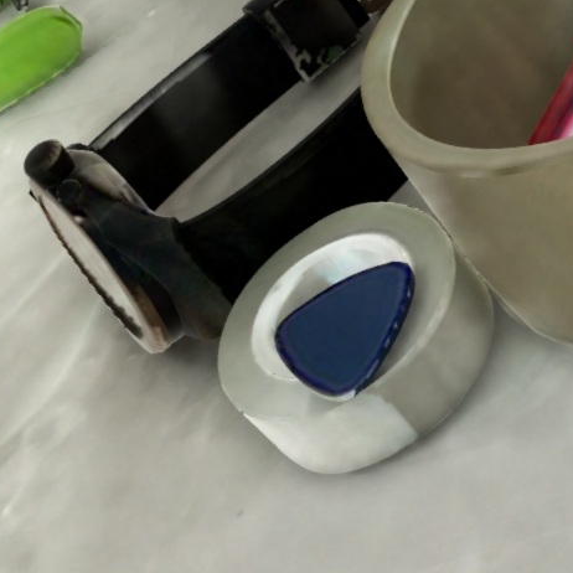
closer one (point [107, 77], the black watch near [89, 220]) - the black watch near [89, 220]
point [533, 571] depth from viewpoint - 26 cm
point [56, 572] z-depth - 33 cm
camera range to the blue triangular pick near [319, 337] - 30 cm
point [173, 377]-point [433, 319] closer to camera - point [433, 319]
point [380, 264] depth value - 31 cm
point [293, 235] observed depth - 33 cm
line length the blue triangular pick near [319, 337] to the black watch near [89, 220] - 6 cm
